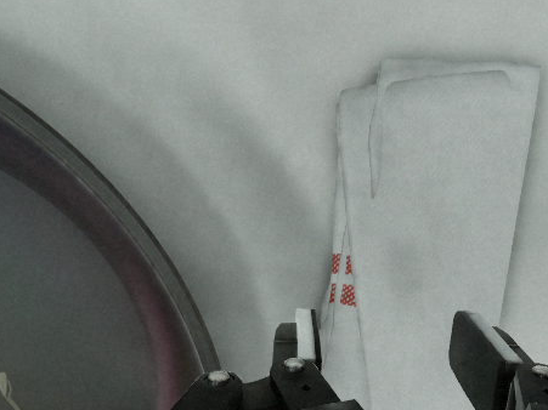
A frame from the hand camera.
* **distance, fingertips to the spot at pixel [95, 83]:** 0.15 m
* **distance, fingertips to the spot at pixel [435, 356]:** 0.06 m
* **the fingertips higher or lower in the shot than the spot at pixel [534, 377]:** higher
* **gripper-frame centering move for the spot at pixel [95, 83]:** 0.11 m to the left and 0.08 m up
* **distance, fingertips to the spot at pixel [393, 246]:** 0.05 m
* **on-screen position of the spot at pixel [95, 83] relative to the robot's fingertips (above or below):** above
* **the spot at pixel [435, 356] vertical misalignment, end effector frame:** 0.03 m down
